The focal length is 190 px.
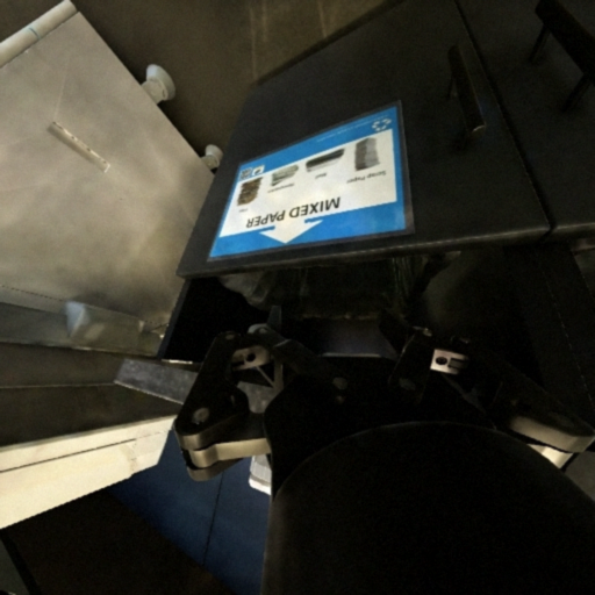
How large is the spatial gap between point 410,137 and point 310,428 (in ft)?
1.088

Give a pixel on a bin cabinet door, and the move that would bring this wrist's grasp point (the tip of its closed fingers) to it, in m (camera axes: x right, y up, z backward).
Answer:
[425, 144], offset (0.125, 0.195, -0.051)

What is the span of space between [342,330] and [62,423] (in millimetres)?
732

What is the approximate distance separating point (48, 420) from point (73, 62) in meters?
0.798

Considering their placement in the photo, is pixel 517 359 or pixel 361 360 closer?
pixel 361 360

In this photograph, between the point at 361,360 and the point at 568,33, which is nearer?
the point at 361,360

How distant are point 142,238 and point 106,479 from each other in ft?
2.198

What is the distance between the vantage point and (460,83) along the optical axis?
7.58 inches

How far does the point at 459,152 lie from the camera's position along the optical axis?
0.202 m

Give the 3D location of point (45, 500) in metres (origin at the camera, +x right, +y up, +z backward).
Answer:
(-0.546, -0.440, -0.406)

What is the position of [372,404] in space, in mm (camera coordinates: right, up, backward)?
(28, -41, -71)

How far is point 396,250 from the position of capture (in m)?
0.194

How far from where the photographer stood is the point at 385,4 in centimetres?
43.4

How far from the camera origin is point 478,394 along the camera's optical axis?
9.4cm

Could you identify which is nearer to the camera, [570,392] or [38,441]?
[570,392]

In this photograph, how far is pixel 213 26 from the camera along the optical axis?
1.619ft

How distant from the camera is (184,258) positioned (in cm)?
33.6

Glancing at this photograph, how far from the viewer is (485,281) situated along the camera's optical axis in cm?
20.3
